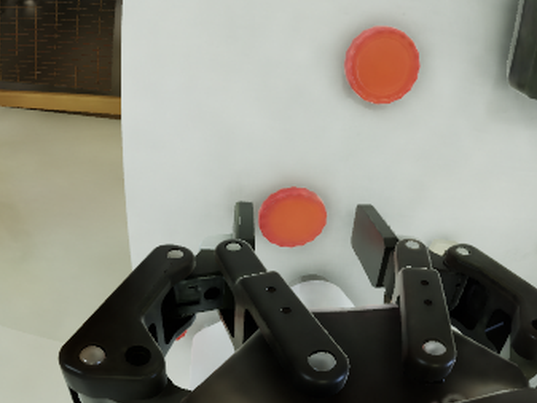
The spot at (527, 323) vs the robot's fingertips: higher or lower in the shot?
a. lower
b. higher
a

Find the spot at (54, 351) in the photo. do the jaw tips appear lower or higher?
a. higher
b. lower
a

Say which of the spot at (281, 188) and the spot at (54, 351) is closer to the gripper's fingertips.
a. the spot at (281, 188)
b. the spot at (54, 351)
a

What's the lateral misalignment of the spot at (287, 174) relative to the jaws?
0.7 cm left

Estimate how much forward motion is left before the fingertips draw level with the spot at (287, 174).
0.7 cm

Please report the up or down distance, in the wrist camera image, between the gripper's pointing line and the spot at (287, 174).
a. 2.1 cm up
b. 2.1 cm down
a

